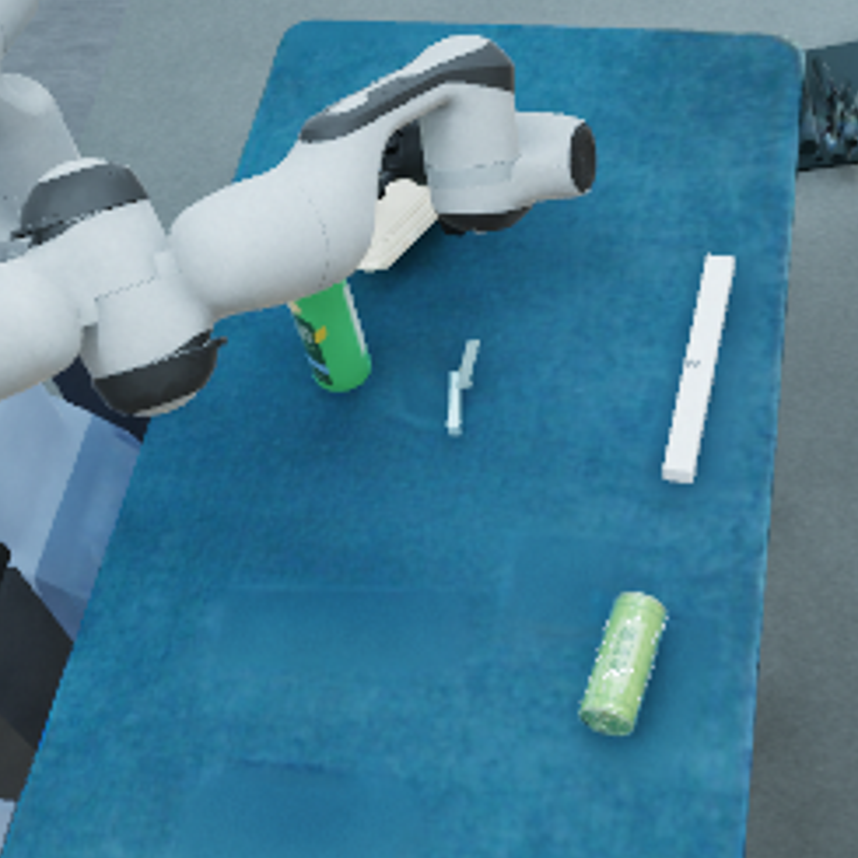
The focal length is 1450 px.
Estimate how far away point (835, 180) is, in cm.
271.0
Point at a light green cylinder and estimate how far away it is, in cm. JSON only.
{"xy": [604, 691], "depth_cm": 136.4}
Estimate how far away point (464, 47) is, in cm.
137.9
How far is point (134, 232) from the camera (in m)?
1.209
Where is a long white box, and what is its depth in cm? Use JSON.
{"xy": [705, 369], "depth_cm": 159.1}
